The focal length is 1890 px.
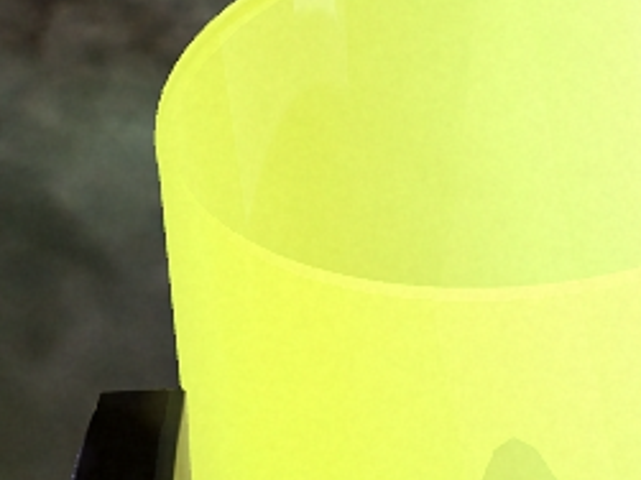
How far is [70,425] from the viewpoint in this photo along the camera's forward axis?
0.700 feet

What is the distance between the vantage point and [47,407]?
0.21m

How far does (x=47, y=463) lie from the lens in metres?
0.21

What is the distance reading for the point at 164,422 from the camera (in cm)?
14.4

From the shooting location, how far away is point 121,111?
0.787 feet

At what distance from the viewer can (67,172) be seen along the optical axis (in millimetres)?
234

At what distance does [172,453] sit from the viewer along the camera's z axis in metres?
0.14

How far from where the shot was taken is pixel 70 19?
24.9cm

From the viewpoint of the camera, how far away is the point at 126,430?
0.469 feet
